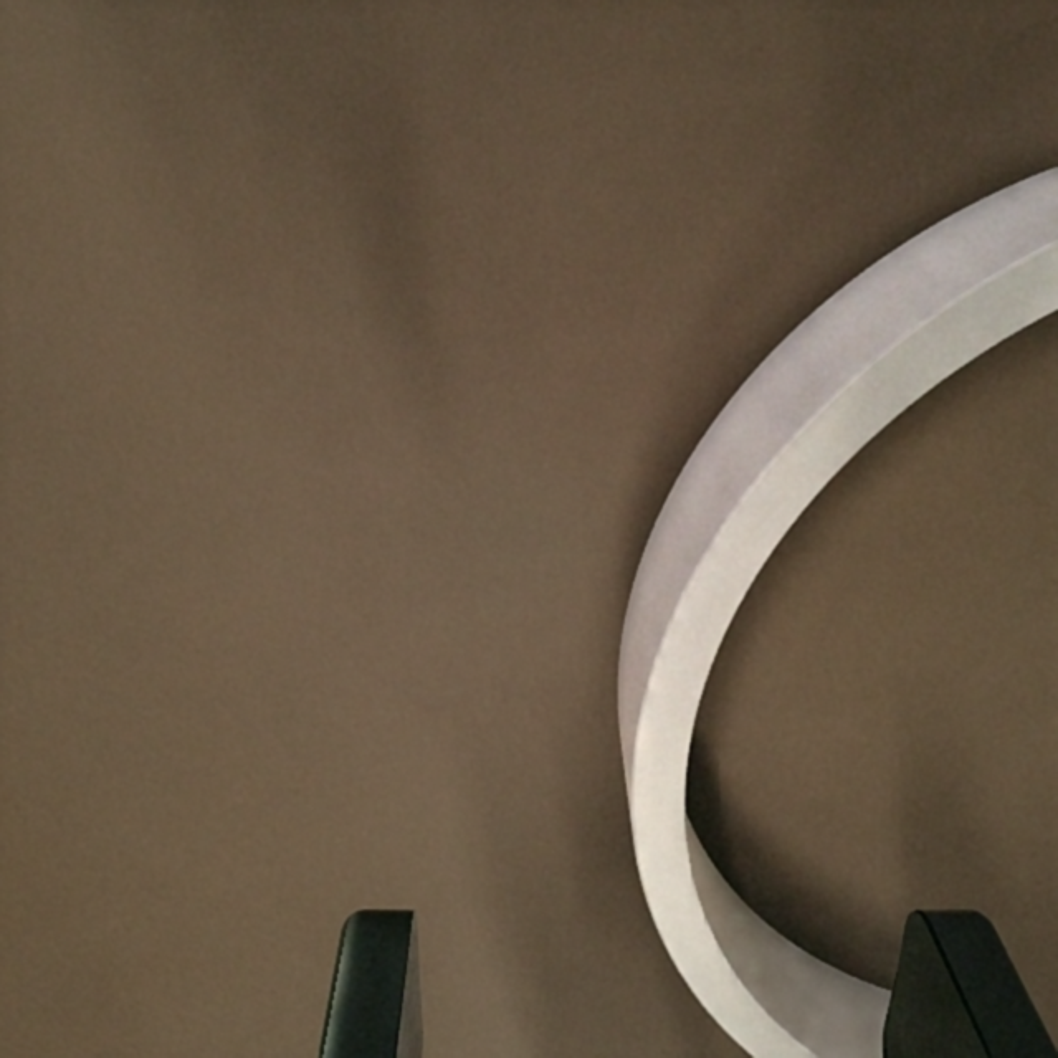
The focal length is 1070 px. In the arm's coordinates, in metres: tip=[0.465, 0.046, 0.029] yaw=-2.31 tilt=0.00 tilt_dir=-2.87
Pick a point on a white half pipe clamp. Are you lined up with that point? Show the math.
White half pipe clamp: at (843, 404)
Where the gripper would land: (604, 639)
Offset right in the picture ≈ 0.023 m
Offset up in the picture ≈ 0.046 m
Picture right, in the arm's axes = (cos(yaw), sin(yaw)) = (cos(-2.31), sin(-2.31)) = (-0.674, -0.739)
Picture up, in the arm's axes = (-sin(yaw), cos(yaw)) = (0.739, -0.674)
Move = offset right × picture right + offset up × picture up = 0.023 × (-0.674, -0.739) + 0.046 × (0.739, -0.674) = (0.018, -0.048) m
Goal = tip + move = (0.465, 0.046) + (0.018, -0.048) = (0.483, -0.002) m
Distance to move = √(0.018² + (-0.048)²) = 0.051 m
Lined up (within 0.02 m)? 0.051 ≥ 0.02, so no
